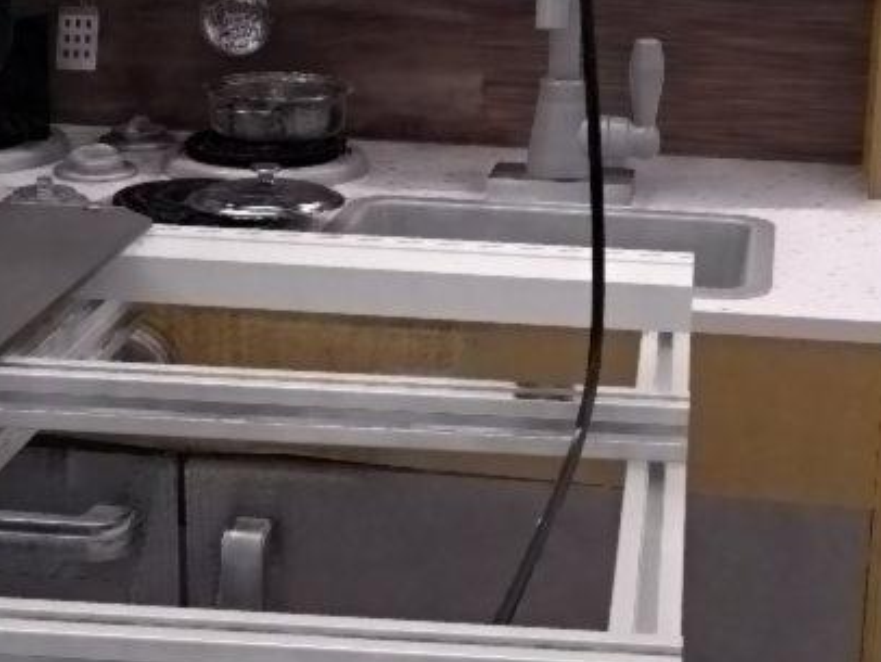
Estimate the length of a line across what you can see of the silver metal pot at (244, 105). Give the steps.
Real size ≈ 8.7 cm
Opposite edges: (210, 107), (344, 107)
Size in the image = 344 - 210 = 134 px
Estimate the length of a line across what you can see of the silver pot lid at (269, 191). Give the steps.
Real size ≈ 8.4 cm
Opposite edges: (193, 191), (338, 191)
Size in the image = 338 - 193 = 145 px
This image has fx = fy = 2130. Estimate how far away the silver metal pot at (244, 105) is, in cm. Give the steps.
Depth = focal length * real size / size in the image = 2130 * 8.7 / 134 = 138.3 cm
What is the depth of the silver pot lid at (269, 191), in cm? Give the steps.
Depth = focal length * real size / size in the image = 2130 * 8.4 / 145 = 123.4 cm
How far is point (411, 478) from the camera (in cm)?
115.2
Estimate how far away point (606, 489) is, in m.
1.142
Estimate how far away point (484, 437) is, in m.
0.719
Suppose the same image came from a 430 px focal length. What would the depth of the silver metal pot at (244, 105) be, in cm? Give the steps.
Depth = focal length * real size / size in the image = 430 * 8.7 / 134 = 27.9 cm
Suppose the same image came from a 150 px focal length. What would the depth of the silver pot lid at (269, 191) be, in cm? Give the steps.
Depth = focal length * real size / size in the image = 150 * 8.4 / 145 = 8.7 cm
